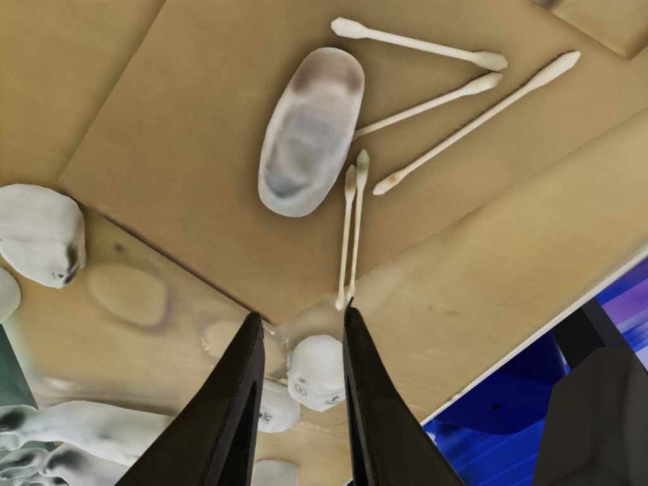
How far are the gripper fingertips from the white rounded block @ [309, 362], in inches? Approx. 4 in.
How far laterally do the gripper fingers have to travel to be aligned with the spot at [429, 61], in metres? 0.04 m to the right.
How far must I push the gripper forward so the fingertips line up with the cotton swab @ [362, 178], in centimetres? Approx. 5 cm.
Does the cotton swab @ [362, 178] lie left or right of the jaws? Right.
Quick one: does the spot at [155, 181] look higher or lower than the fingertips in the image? Higher.
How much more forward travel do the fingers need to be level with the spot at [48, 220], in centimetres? Approx. 6 cm.
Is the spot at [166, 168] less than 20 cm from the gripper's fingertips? Yes.
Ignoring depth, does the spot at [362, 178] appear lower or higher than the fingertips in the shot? Higher.
